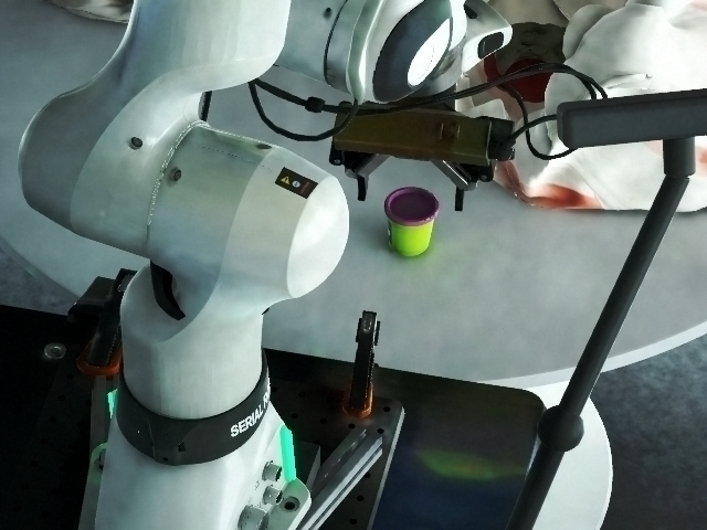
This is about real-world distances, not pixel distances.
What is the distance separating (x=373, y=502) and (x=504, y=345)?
283 millimetres

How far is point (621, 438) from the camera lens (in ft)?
11.538

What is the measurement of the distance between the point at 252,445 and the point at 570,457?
125.7cm

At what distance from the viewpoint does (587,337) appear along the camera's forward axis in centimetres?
263.6

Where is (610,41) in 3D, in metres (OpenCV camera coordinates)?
(0.235, -0.205, 2.623)

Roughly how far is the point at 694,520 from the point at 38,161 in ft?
4.972

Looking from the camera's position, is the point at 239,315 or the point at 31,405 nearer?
the point at 239,315

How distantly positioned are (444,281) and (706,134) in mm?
634

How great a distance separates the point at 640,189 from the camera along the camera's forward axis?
274.0 cm

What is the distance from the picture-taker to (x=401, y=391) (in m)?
2.510

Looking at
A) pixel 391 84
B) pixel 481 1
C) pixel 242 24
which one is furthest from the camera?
pixel 481 1

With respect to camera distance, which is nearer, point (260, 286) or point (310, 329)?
point (260, 286)

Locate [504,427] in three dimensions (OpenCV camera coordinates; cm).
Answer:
(13.1, 14.1, 248.0)

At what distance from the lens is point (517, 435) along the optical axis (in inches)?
97.41

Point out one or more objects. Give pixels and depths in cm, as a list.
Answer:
- play dough tub (421, 235): 268.6 cm

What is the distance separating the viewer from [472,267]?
269.7cm

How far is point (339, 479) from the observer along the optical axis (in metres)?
2.393

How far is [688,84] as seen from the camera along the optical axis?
2.673m
